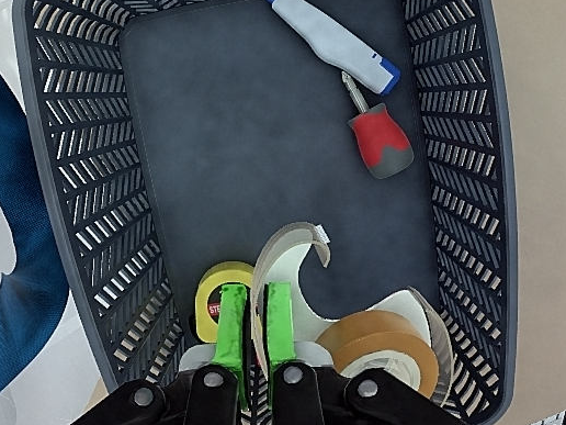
Distance of the correction tape seen at [375, 76] from the lens? Answer in metres.
about 0.279 m

distance camera pixel [562, 174]
Answer in metres.
about 0.324 m

Of pixel [525, 269] and the stubby screwdriver seen at [384, 161], which sits deeper in the scene?
pixel [525, 269]

What's the distance to the grey plastic basket seen at [289, 146] from the camera position? Answer in metres.
about 0.304 m

Could you figure out which of pixel [422, 277] and pixel [312, 412] is farther away?
pixel [422, 277]

